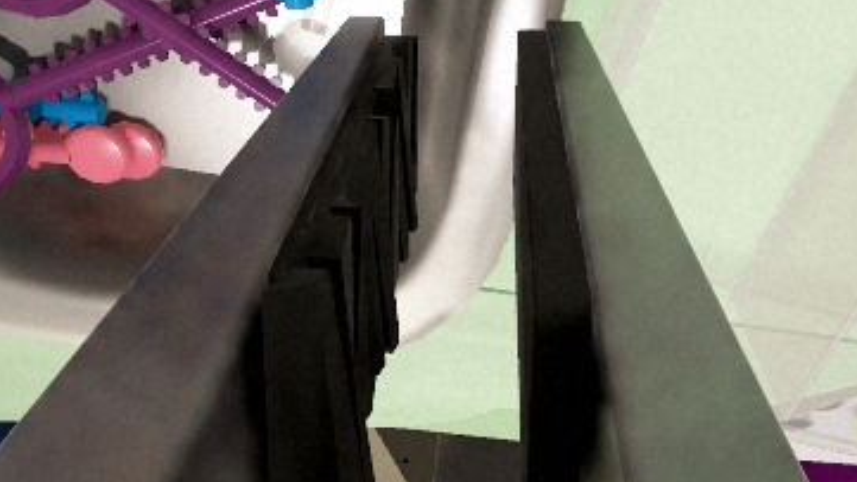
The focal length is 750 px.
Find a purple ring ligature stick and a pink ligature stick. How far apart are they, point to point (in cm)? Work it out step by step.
Purple ring ligature stick: at (181, 32), depth: about 11.7 cm
Pink ligature stick: at (100, 162), depth: about 13.1 cm
Gap across the image: about 2.9 cm
Depth gap = 13.1 - 11.7 = 1.4 cm
Total distance = sqrt(gap across the image^2 + depth gap^2) = sqrt(2.9^2 + 1.4^2) = 3.2 cm
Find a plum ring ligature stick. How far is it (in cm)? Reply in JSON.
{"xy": [72, 72], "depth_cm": 12.1}
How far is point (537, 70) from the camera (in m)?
0.07
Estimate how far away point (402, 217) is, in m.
0.07
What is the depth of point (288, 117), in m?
0.06
